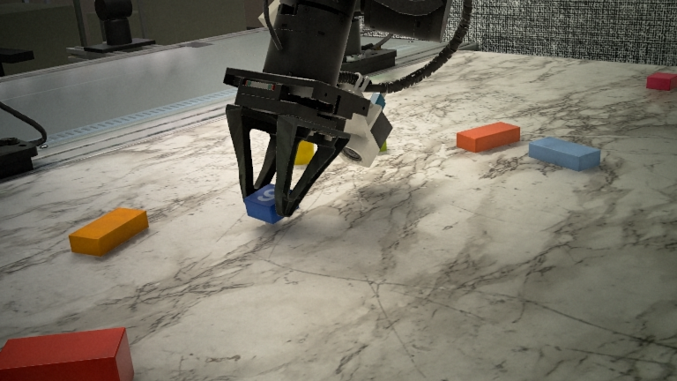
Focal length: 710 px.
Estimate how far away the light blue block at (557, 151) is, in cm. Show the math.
True size ≈ 6.6 cm
Edge pixels: (528, 144), (600, 163)
Size in the image = √((600 − 528)² + (163 − 144)²) = 74 px
Depth = focal length × true size / size in the image = 710 × 6.6 / 74 = 63.3 cm
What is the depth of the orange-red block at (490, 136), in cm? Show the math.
True size ≈ 6.6 cm
Edge pixels: (456, 145), (519, 129)
Size in the image = √((519 − 456)² + (145 − 129)²) = 65 px
Depth = focal length × true size / size in the image = 710 × 6.6 / 65 = 72.1 cm
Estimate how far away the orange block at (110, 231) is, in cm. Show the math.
True size ≈ 6.3 cm
Edge pixels: (73, 252), (146, 211)
Size in the image = √((146 − 73)² + (252 − 211)²) = 84 px
Depth = focal length × true size / size in the image = 710 × 6.3 / 84 = 53.2 cm
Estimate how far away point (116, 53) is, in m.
1.48
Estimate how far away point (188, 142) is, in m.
0.80
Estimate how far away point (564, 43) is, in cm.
118.9
